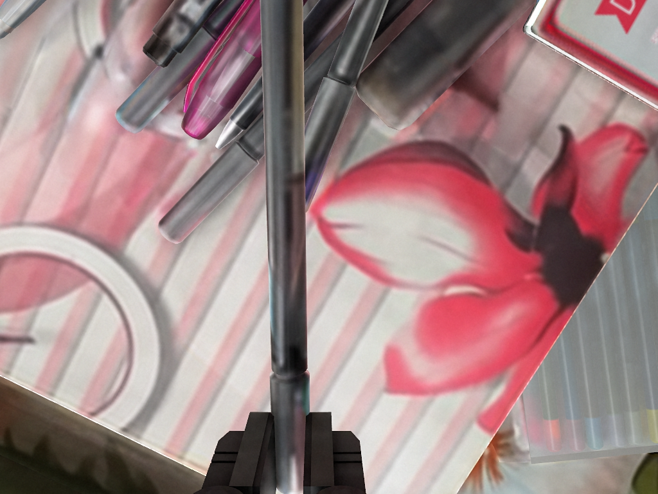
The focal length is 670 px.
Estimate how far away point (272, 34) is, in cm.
14.2
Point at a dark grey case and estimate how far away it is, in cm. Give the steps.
Location: (396, 73)
Edge pixels: (415, 16), (467, 68)
Apparent size = sqrt((467 - 415)^2 + (68 - 16)^2) = 74 px
Actual size ≈ 2.2 cm
Distance = focal length * actual size / apparent size = 670 * 2.2 / 74 = 19.9 cm
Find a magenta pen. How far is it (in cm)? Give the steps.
Location: (235, 73)
Edge pixels: (206, 55), (248, 84)
Apparent size = sqrt((248 - 206)^2 + (84 - 55)^2) = 51 px
Actual size ≈ 1.5 cm
Distance = focal length * actual size / apparent size = 670 * 1.5 / 51 = 19.7 cm
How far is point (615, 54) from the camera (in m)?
0.198
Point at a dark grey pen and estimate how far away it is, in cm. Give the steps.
Location: (181, 219)
Edge pixels: (207, 169), (230, 192)
Apparent size = sqrt((230 - 207)^2 + (192 - 169)^2) = 33 px
Actual size ≈ 1.0 cm
Distance = focal length * actual size / apparent size = 670 * 1.0 / 33 = 20.3 cm
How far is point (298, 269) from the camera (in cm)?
15.9
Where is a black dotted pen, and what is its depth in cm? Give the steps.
Location: (176, 18)
Edge pixels: (164, 13), (194, 36)
Apparent size = sqrt((194 - 164)^2 + (36 - 13)^2) = 38 px
Actual size ≈ 1.0 cm
Distance = focal length * actual size / apparent size = 670 * 1.0 / 38 = 17.6 cm
